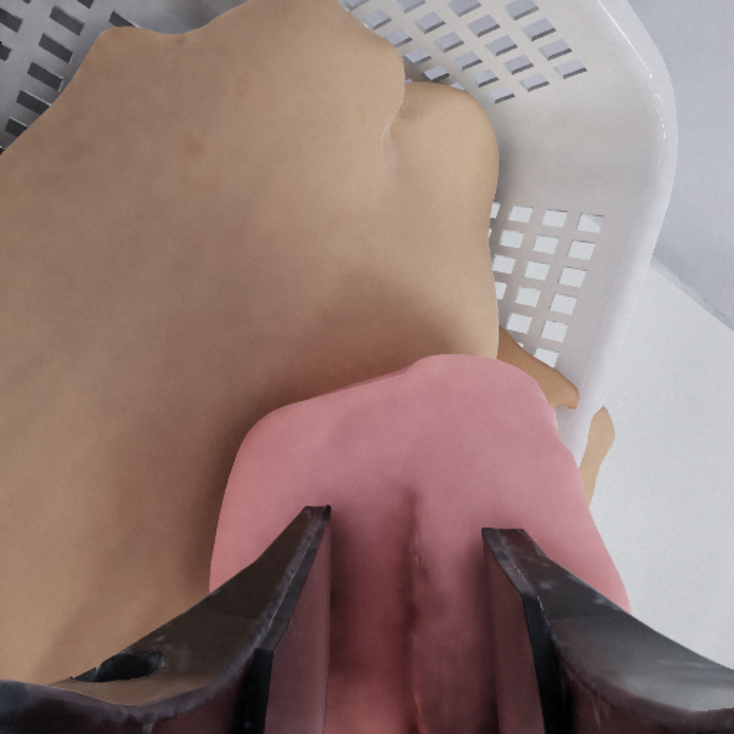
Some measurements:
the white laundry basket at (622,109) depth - 248 millimetres.
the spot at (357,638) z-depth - 128 millimetres.
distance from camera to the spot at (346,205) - 177 millimetres.
